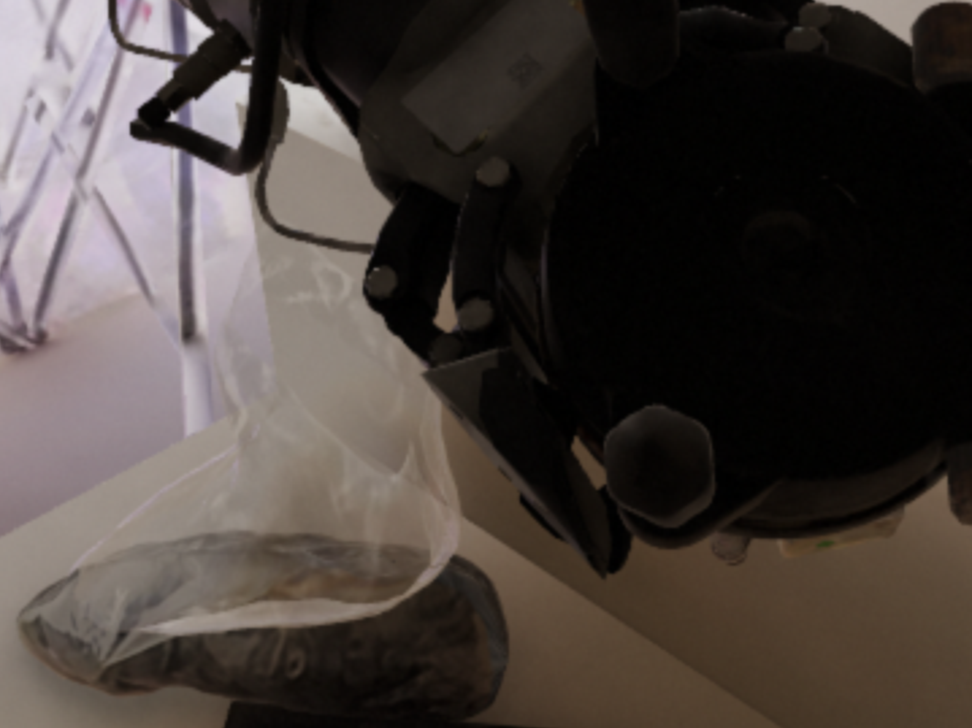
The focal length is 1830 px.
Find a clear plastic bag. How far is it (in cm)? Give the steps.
Position in the image: (217, 583)
Edges: (198, 468), (508, 663)
Apparent span = √((508 − 198)² + (663 − 468)²) = 366 px
Real span ≈ 13.2 cm
Depth = focal length × real span / apparent span = 1830 × 13.2 / 366 = 66.0 cm
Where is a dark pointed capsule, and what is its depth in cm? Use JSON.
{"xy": [645, 17], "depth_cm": 34.0}
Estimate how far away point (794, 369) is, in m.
0.341
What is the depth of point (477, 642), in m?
0.649
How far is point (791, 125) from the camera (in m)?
0.357
